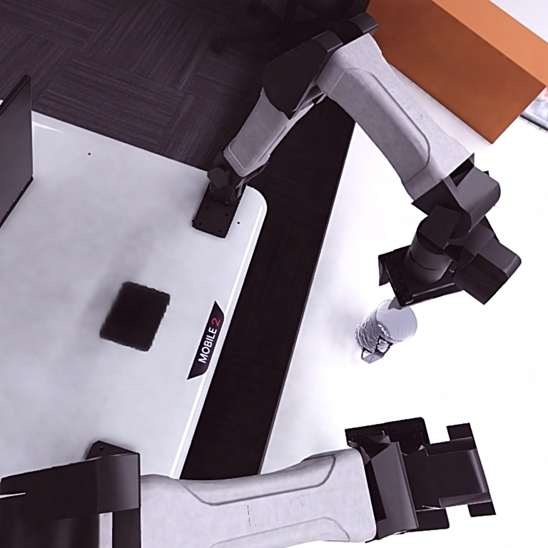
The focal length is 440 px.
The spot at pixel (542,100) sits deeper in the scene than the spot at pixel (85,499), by 37.8 inches.
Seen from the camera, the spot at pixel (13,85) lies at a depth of 71.7 inches.
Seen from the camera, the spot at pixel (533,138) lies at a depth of 46.9 inches.
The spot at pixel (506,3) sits 57.6 inches from the camera.
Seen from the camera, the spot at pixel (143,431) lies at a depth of 26.8 inches.
